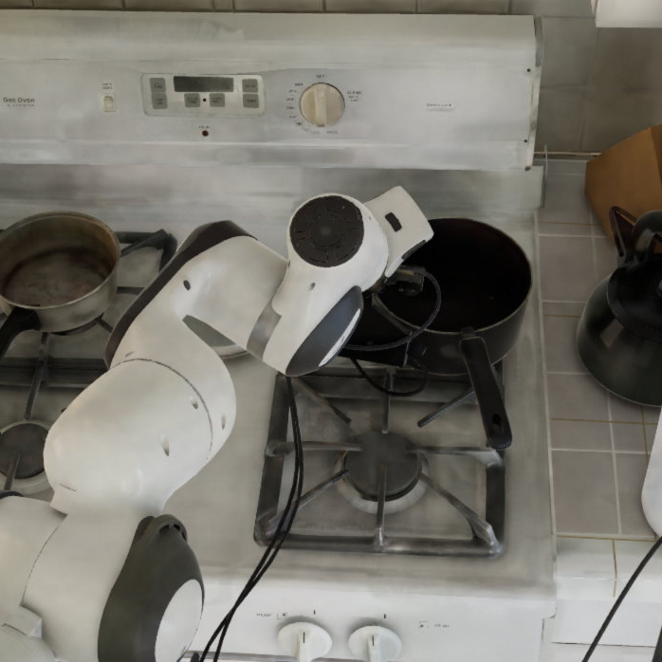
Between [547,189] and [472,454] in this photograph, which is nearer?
[472,454]

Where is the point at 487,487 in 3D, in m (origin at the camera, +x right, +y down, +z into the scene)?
(0.171, 0.172, 1.548)

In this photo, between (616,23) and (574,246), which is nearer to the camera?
(616,23)

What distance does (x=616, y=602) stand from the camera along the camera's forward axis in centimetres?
108.6

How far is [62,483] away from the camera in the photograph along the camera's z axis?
1.062 m

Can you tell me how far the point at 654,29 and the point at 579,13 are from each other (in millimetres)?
95

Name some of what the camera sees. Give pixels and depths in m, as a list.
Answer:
- stove knob (296,634): 1.490 m
- saucepan (34,282): 1.734 m
- burner grate (495,497): 1.532 m

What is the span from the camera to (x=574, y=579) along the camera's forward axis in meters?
1.463

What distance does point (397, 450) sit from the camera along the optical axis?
1580 millimetres

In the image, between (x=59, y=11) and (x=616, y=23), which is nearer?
(x=616, y=23)

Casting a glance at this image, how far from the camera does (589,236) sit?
176.8 cm

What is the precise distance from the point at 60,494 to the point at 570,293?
2.726 feet

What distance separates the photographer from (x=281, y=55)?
164.1 cm

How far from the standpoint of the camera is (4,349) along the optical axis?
159.2 cm

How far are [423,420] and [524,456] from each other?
120 millimetres

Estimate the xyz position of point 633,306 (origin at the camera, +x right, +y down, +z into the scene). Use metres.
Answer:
(0.336, -0.027, 1.567)

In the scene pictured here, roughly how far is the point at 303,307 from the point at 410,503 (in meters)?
0.340

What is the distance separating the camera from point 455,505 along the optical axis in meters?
1.499
